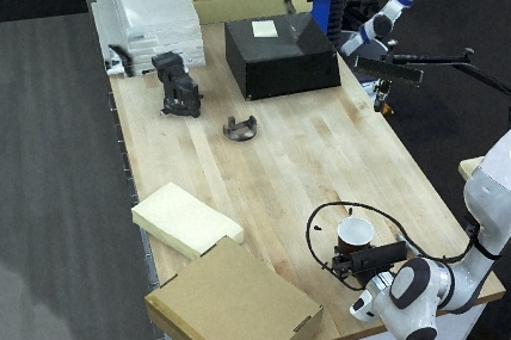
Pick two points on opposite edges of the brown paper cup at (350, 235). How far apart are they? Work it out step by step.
Actual size ~ 9.2 cm
Opposite edges: (337, 240), (373, 227)
Size in pixels = sqrt((373 - 337)**2 + (240 - 227)**2) = 38 px
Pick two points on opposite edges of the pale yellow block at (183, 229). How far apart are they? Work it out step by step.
Actual size ~ 14.1 cm
Opposite edges: (173, 247), (201, 202)
Size in pixels = sqrt((201 - 173)**2 + (247 - 202)**2) = 53 px
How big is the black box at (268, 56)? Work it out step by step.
Actual size ~ 37.2 cm
Opposite edges: (227, 63), (335, 47)
Size in pixels = sqrt((335 - 227)**2 + (63 - 47)**2) = 109 px
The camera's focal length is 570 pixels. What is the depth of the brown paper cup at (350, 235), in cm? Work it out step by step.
Depth = focal length * actual size / size in pixels = 570 * 9.2 / 38 = 138.0 cm
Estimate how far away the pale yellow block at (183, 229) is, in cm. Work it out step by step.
Depth = focal length * actual size / size in pixels = 570 * 14.1 / 53 = 151.6 cm
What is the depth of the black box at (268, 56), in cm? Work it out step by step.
Depth = focal length * actual size / size in pixels = 570 * 37.2 / 109 = 194.5 cm
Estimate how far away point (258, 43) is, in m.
1.810
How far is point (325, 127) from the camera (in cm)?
178.6
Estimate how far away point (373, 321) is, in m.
1.280
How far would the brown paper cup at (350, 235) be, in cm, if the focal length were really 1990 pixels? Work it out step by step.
Depth = focal length * actual size / size in pixels = 1990 * 9.2 / 38 = 481.8 cm
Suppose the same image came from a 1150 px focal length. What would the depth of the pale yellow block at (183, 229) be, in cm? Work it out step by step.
Depth = focal length * actual size / size in pixels = 1150 * 14.1 / 53 = 305.9 cm
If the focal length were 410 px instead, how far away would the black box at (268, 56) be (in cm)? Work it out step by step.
Depth = focal length * actual size / size in pixels = 410 * 37.2 / 109 = 139.9 cm
